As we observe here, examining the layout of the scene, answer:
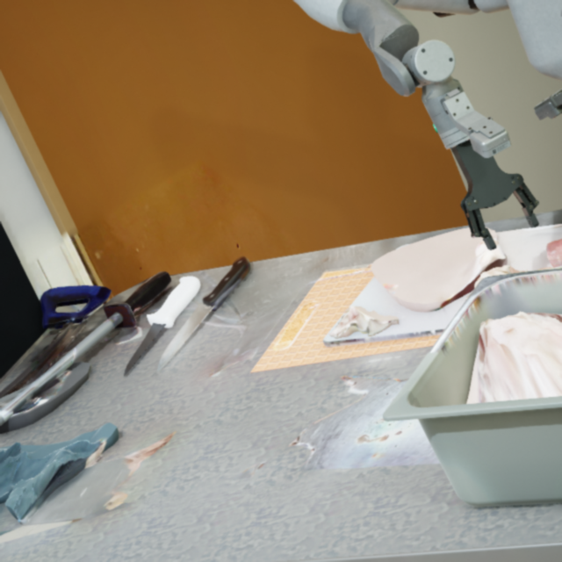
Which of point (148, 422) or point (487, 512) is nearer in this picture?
point (487, 512)

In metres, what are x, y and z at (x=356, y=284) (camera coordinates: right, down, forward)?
(0.117, 0.006, 3.094)

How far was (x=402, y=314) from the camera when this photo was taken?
114.39 inches

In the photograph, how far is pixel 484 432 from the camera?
227.8cm

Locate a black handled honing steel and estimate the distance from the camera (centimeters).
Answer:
[133, 302], 331.7 centimeters

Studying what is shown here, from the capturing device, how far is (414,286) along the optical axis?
2.932m

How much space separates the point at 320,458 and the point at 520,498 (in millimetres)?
390

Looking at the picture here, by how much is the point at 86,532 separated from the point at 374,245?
77.2 cm

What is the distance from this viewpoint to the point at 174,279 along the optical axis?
3423mm

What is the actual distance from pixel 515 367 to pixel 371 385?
0.384 meters

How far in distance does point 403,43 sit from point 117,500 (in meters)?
0.746

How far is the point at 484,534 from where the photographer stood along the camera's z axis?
2306 mm

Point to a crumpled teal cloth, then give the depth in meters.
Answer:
[29,476], 2.916 meters

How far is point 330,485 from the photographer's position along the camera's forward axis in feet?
8.378

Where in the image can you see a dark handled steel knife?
[218,299]

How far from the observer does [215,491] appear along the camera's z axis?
8.733 ft

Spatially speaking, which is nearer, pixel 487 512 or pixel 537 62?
pixel 487 512

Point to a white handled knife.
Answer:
(179, 304)

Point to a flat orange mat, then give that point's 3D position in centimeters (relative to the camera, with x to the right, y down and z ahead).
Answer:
(293, 345), at (1.9, 9.7, 298.1)

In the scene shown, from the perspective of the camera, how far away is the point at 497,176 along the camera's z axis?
271.5 cm

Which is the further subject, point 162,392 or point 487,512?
point 162,392

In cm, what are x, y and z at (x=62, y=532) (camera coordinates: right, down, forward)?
(-30.0, 34.6, 272.7)
